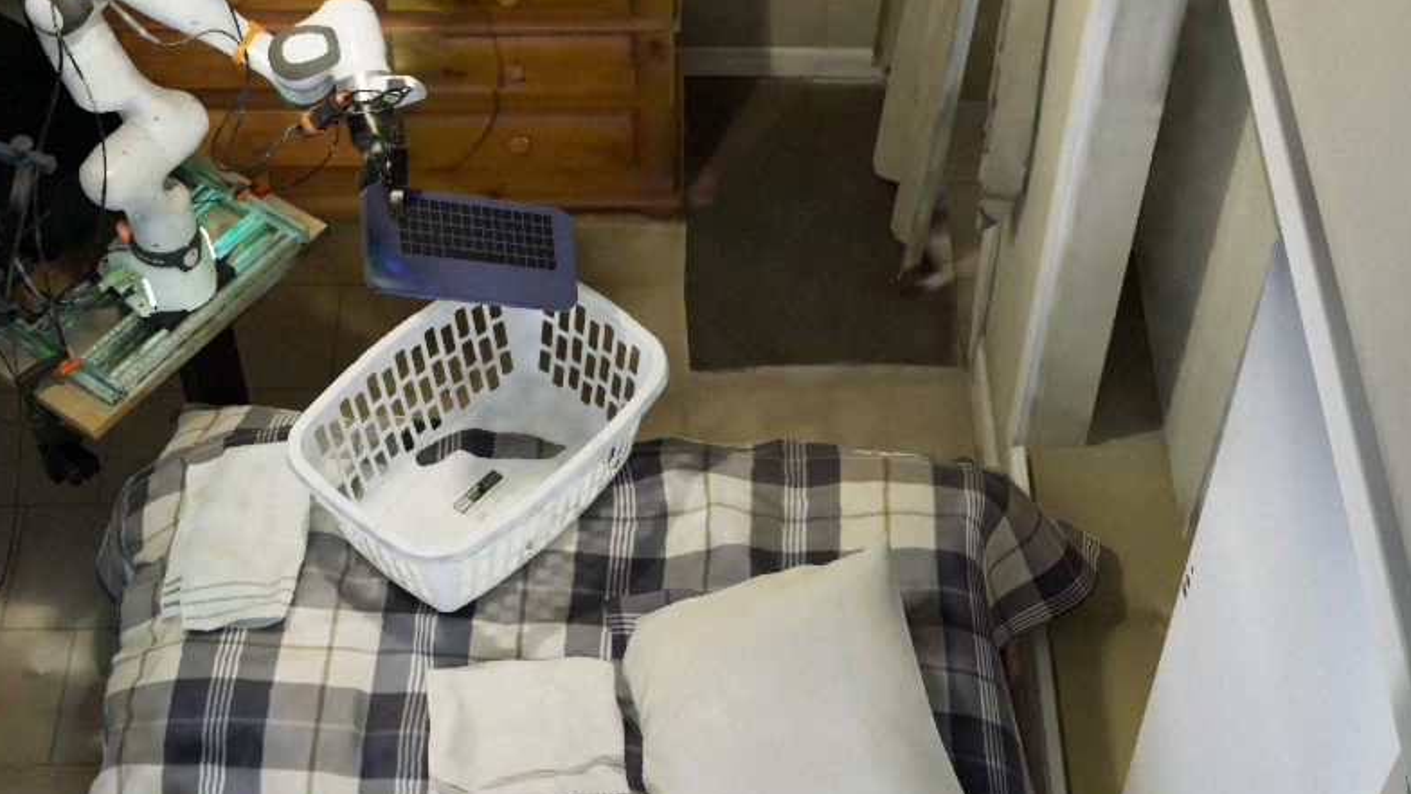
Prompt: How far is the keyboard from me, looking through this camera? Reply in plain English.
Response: 3.56 metres.

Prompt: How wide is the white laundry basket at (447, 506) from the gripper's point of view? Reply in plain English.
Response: About 0.59 metres, judging by the image.

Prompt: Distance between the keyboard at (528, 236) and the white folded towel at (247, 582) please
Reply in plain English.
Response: Somewhere around 0.73 metres.

